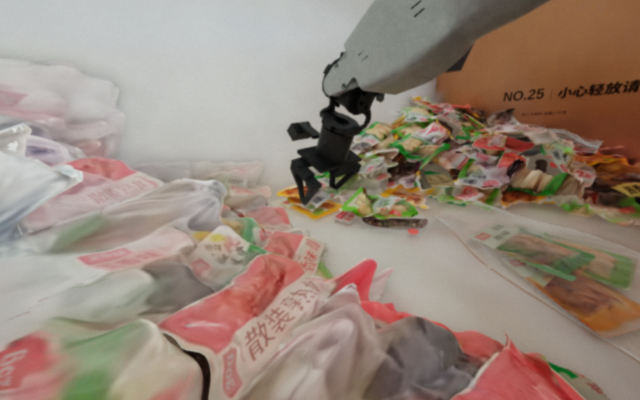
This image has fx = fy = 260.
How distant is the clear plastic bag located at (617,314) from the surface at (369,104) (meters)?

approximately 0.362m

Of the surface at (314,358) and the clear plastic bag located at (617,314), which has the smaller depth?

the surface at (314,358)

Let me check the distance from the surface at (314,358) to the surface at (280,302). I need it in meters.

approximately 0.057m

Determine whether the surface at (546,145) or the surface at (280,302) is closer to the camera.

the surface at (280,302)

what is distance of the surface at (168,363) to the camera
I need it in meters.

approximately 0.159m

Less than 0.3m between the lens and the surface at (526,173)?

no

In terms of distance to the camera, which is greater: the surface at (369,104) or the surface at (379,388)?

the surface at (369,104)

